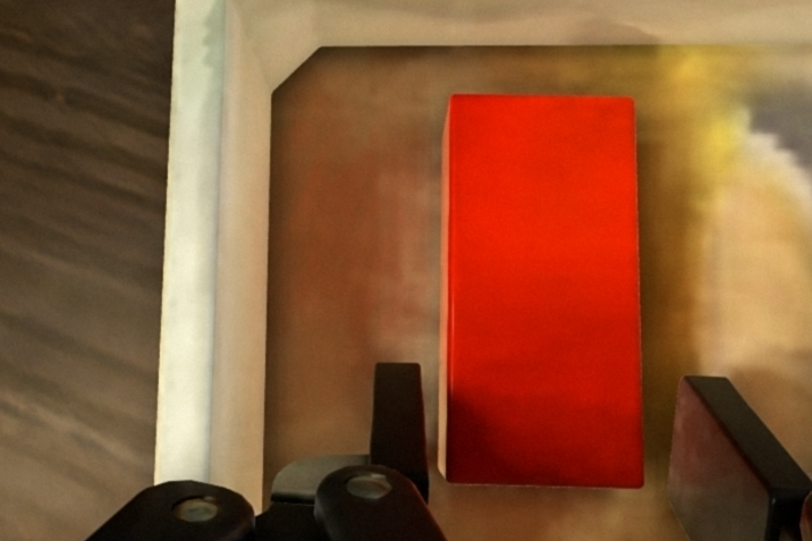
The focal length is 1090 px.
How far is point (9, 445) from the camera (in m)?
0.197
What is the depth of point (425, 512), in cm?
11.6
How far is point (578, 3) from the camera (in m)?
0.180
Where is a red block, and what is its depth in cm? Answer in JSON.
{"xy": [546, 304], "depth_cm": 16.4}
